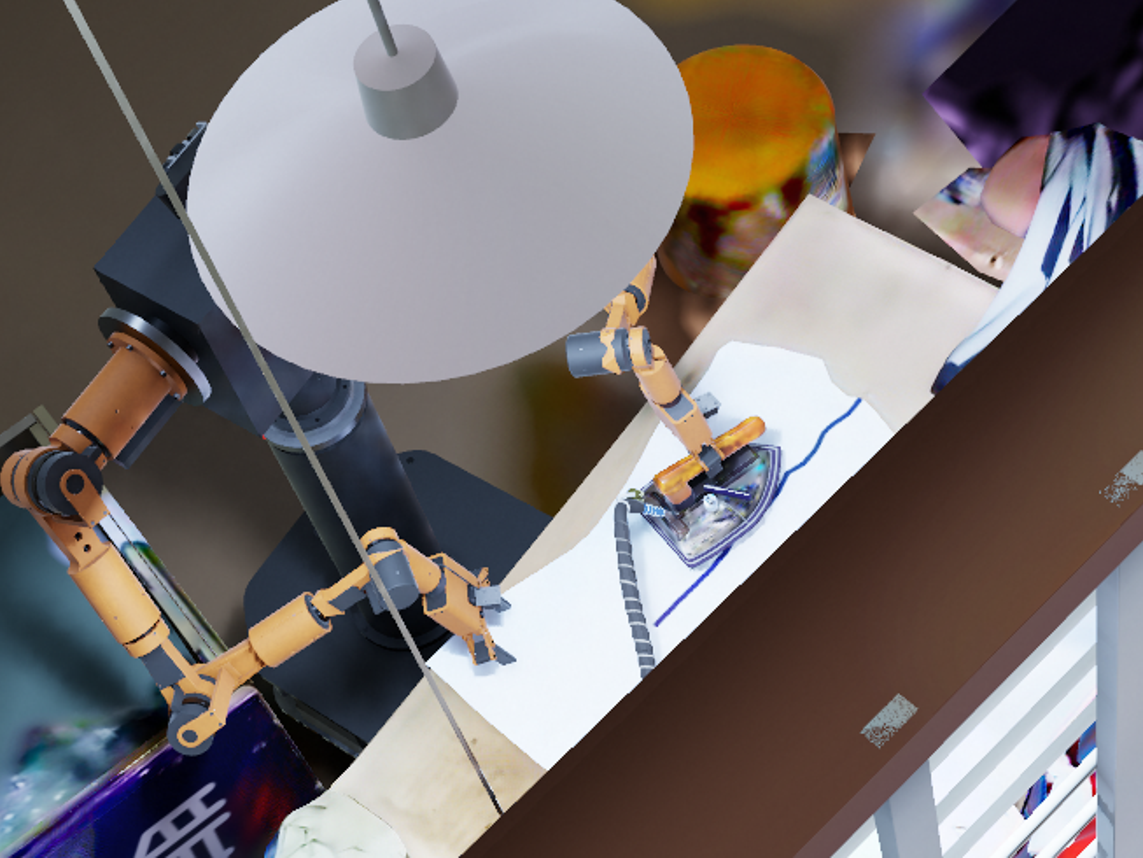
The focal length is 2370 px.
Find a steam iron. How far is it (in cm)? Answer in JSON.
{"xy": [732, 512], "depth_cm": 321.4}
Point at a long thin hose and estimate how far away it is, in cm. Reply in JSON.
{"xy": [646, 659], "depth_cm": 301.5}
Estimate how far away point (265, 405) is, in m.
3.026
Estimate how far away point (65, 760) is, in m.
3.240
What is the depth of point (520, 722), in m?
3.194
